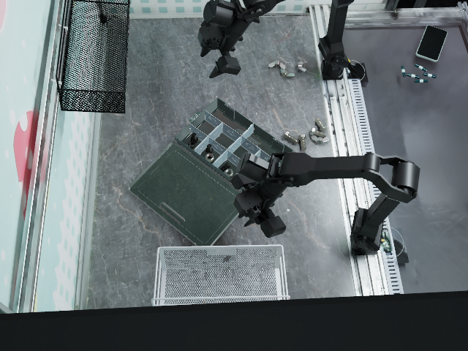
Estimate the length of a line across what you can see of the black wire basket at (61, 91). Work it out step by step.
Physical size ≈ 15.6 cm
Edges: (58, 54), (127, 56)
Apparent size = √((127 − 58)² + (56 − 54)²) = 69 px
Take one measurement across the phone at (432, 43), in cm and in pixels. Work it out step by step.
Physical size ≈ 7.6 cm
Edges: (421, 39), (442, 47)
Apparent size = √((442 − 421)² + (47 − 39)²) = 22 px
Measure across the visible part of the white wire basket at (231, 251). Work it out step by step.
Physical size ≈ 25.7 cm
Edges: (155, 276), (285, 270)
Apparent size = √((285 − 155)² + (276 − 270)²) = 130 px
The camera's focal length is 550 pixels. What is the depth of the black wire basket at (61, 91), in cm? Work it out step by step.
Depth = focal length × physical size / apparent size = 550 × 15.6 / 69 = 124.3 cm
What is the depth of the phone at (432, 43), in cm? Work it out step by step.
Depth = focal length × physical size / apparent size = 550 × 7.6 / 22 = 190.0 cm
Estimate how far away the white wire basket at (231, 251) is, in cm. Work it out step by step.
Depth = focal length × physical size / apparent size = 550 × 25.7 / 130 = 108.7 cm
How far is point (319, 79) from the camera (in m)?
1.80
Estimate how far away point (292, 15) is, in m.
1.94
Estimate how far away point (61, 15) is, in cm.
132.5
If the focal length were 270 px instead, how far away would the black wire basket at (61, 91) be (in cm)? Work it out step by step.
Depth = focal length × physical size / apparent size = 270 × 15.6 / 69 = 61.0 cm
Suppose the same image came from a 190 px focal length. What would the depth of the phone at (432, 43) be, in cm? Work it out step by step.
Depth = focal length × physical size / apparent size = 190 × 7.6 / 22 = 65.6 cm
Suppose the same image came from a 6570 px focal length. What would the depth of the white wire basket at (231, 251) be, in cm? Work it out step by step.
Depth = focal length × physical size / apparent size = 6570 × 25.7 / 130 = 1298.8 cm
